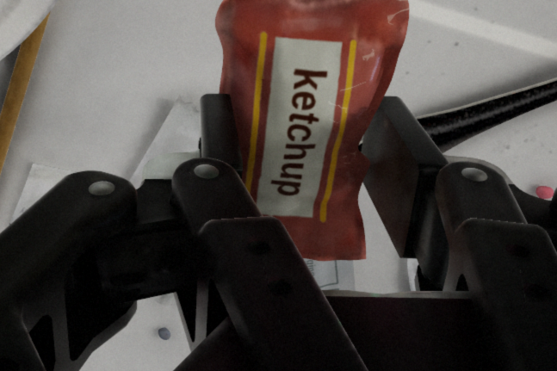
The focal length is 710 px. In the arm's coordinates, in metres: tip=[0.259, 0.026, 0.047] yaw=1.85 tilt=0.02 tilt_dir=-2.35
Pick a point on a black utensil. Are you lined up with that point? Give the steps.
Black utensil: at (462, 117)
Going straight down, the gripper lands at: (253, 22)
Error right in the image ≈ 0.080 m
Error up in the image ≈ -0.032 m
Image right, in the arm's axes = (cos(yaw), sin(yaw)) = (cos(1.85), sin(1.85)) = (-0.276, 0.961)
Image up, in the arm's axes = (-sin(yaw), cos(yaw)) = (-0.961, -0.276)
Move = error right * image right + error up * image up = 0.080 * (-0.276, 0.961) + (-0.032) * (-0.961, -0.276) = (0.009, 0.086) m
Goal = tip + move = (0.259, 0.026) + (0.009, 0.086) = (0.268, 0.112) m
Distance to move = sqrt(0.009^2 + 0.086^2) = 0.086 m
Lined up (within 0.02 m)? 0.086 >= 0.02, so no
